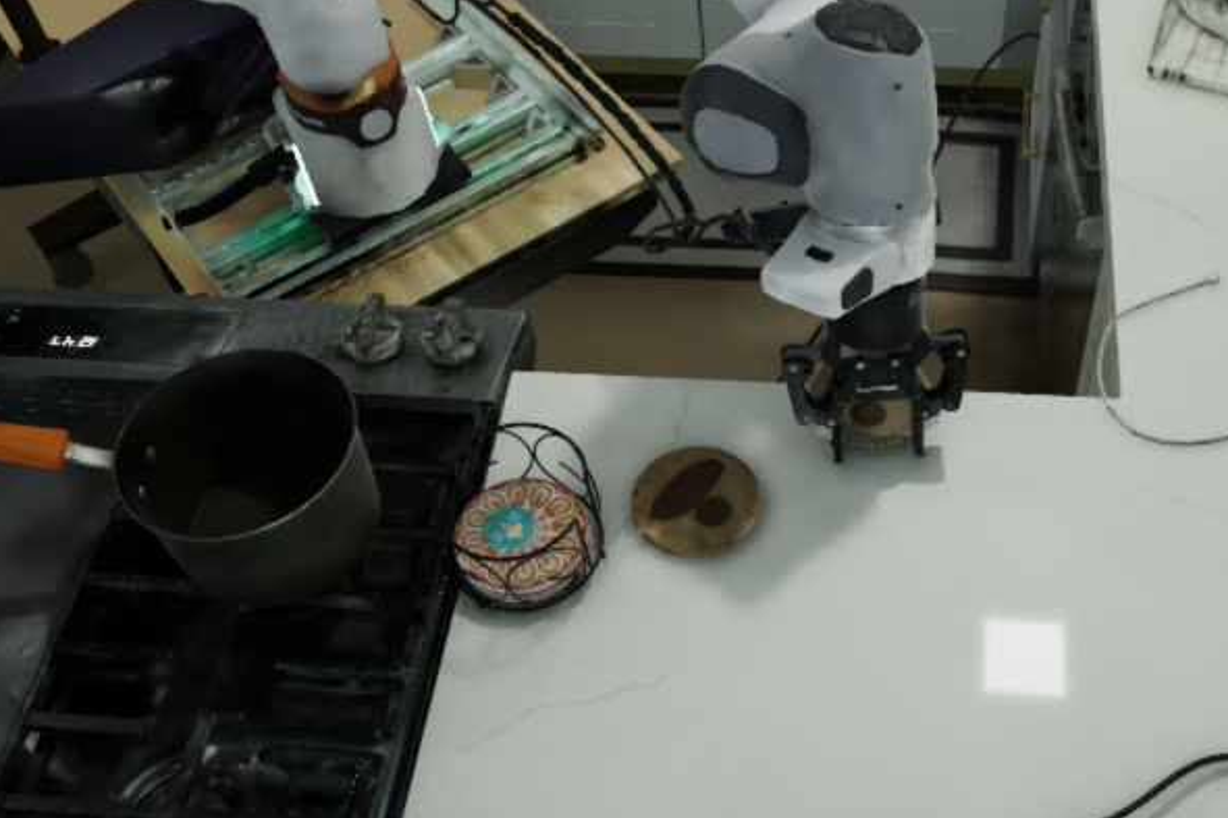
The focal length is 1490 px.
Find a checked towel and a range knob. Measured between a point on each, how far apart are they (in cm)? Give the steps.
Checked towel: pixel (1208, 61), depth ≈ 141.3 cm
Range knob: pixel (368, 331), depth ≈ 124.2 cm
Difference in the image plane ≈ 79.7 cm
Depth difference = 141.3 − 124.2 = 17.1 cm
Total distance = √(difference in the image plane² + depth difference²) = √(79.7² + 17.1²) = 81.5 cm
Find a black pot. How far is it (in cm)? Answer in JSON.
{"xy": [248, 451], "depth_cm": 115.9}
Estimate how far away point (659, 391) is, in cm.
122.9
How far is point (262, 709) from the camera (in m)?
1.097
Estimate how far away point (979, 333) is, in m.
2.442
